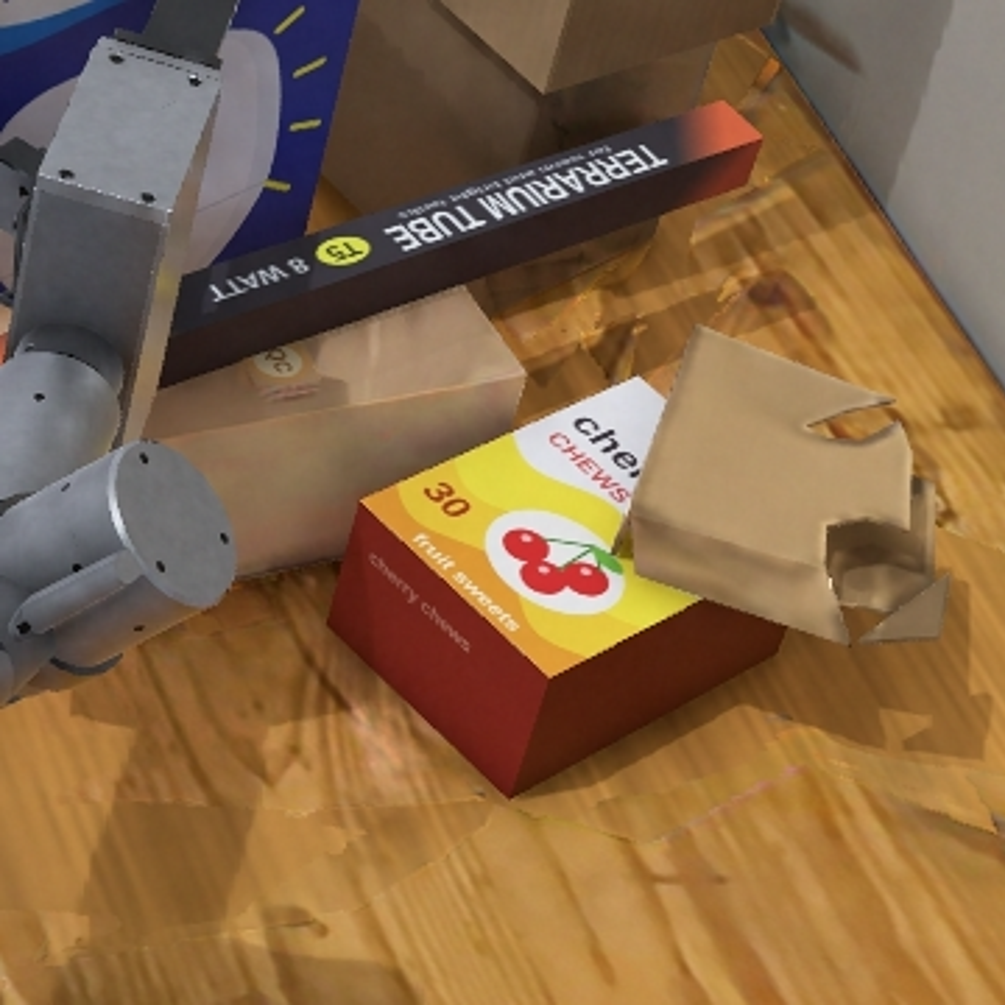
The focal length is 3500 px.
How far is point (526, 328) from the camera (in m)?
1.56
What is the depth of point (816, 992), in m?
1.32
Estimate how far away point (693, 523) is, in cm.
134.7
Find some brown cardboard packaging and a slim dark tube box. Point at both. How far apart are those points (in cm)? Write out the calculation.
Brown cardboard packaging: at (755, 473), depth ≈ 138.0 cm
Slim dark tube box: at (286, 297), depth ≈ 134.6 cm
Gap across the image ≈ 19.1 cm
Depth gap = 138.0 - 134.6 = 3.4 cm
Distance = √(gap across the image² + depth gap²) = √(19.1² + 3.4²) = 19.4 cm
